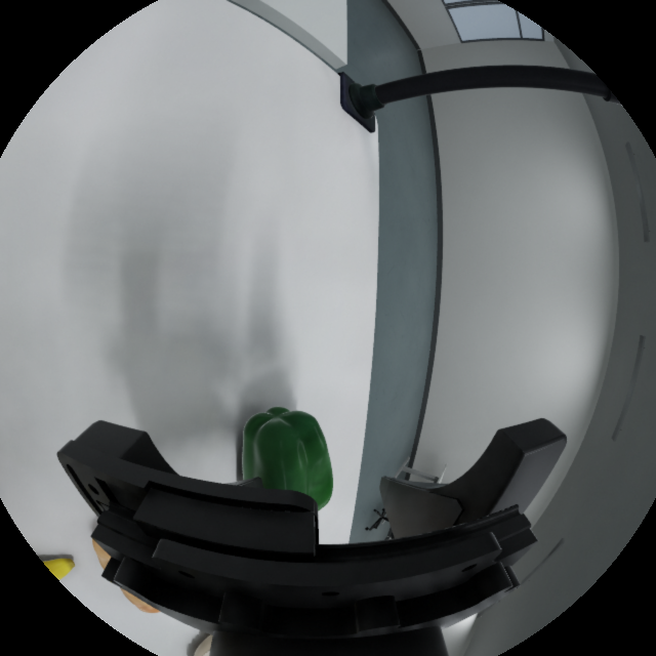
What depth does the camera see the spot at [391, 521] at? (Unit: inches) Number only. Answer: 4.3
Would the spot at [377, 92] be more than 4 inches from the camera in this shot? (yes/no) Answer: Yes.
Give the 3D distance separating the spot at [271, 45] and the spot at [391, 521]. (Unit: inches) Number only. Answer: 14.6
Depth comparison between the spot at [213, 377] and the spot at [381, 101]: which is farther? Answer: spot at [381, 101]
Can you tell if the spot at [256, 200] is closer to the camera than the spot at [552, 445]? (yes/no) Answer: No.
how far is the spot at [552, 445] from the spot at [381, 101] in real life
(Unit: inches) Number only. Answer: 13.4
